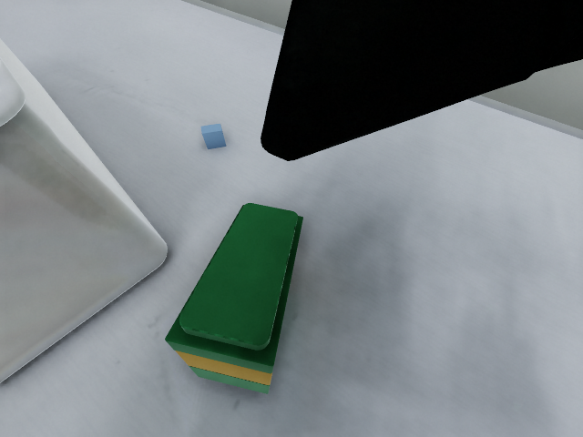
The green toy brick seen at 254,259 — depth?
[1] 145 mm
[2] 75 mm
2
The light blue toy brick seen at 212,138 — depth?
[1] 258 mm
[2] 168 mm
2
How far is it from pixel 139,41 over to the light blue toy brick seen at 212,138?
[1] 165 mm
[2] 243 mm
2
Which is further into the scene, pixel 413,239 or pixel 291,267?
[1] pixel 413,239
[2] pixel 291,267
1
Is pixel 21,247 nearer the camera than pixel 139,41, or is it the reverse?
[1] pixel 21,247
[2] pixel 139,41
1
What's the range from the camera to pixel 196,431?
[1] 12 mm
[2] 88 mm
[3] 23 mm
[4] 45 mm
2
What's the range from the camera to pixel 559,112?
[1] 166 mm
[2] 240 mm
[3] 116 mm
2
